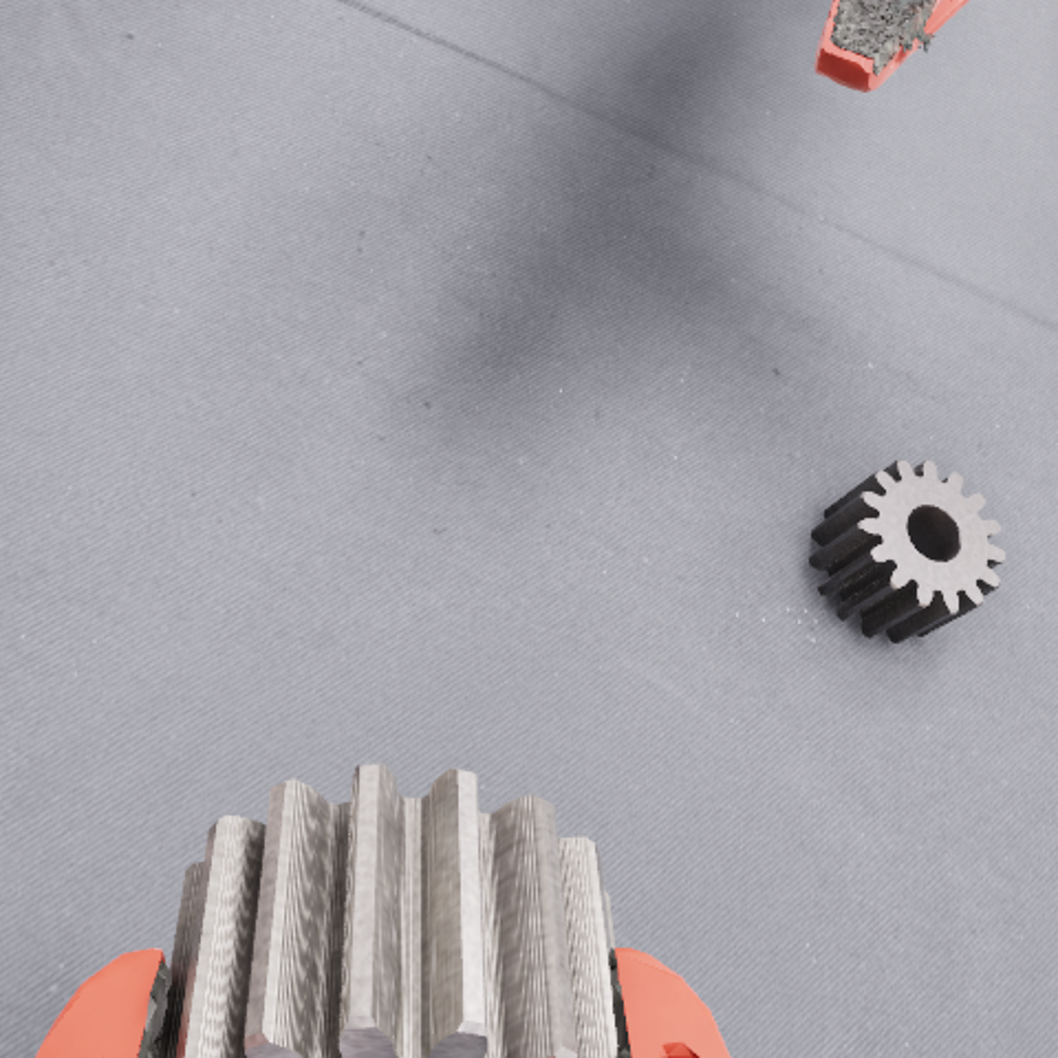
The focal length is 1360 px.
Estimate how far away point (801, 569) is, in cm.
35.8
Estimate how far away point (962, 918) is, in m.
0.331
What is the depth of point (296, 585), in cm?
31.8
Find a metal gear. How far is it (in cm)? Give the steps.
Position in the image: (867, 538)
Edges: (827, 597), (982, 506)
Size in the image = sqrt((982 - 827)**2 + (597 - 506)**2) = 180 px
Actual size ~ 4.5 cm
Distance from the camera = focal length * actual size / size in the image = 1360 * 4.5 / 180 = 34.0 cm
